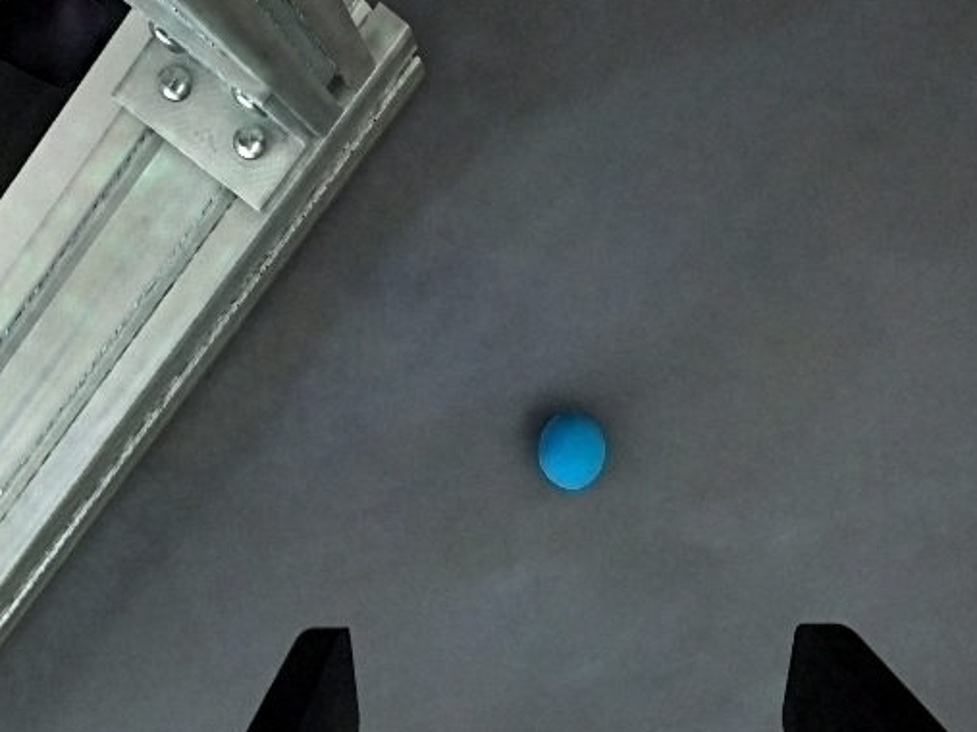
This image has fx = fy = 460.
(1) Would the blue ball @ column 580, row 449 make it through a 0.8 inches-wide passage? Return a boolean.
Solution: False
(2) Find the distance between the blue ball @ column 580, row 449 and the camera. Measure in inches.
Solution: Approx. 8 inches.
